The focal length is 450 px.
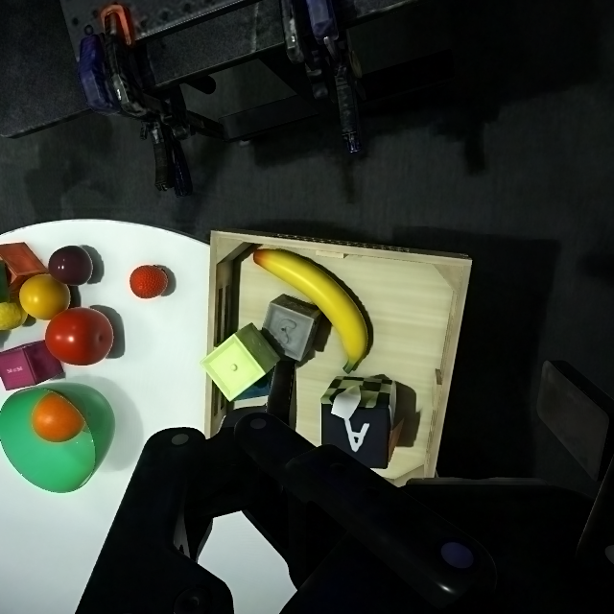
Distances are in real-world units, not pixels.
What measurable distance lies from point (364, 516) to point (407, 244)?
1.20 meters

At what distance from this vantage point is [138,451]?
2.175ft

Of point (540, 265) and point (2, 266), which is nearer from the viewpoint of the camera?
point (2, 266)

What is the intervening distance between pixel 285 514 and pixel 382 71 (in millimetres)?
1123

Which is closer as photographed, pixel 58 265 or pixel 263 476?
pixel 263 476

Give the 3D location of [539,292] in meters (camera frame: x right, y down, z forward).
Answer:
(0.610, -0.039, 1.176)

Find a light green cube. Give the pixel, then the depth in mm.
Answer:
(231, 360), 470 mm

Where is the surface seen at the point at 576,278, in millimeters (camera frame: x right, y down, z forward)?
(690, -73, 1149)

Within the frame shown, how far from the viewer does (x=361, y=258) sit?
51.8 cm

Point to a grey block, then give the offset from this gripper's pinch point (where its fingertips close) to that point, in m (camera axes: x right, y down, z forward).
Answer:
(293, 320), offset (-0.054, -0.008, 0.331)

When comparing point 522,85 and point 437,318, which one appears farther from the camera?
point 522,85

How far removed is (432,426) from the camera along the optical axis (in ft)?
1.70

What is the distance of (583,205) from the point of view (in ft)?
3.64

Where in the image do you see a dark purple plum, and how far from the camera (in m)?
(77,261), 0.571 m

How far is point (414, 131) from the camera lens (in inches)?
45.66

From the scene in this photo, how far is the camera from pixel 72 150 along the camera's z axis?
1.40 meters

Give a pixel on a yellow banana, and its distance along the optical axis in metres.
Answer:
[303, 279], 0.504 metres

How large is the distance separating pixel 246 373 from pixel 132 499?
0.38 metres

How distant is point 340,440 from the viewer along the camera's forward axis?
488mm

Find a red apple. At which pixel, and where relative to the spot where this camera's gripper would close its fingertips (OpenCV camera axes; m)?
(82, 344), offset (-0.320, 0.024, 0.392)

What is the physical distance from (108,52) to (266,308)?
0.31 meters

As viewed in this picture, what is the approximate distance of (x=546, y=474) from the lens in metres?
1.28
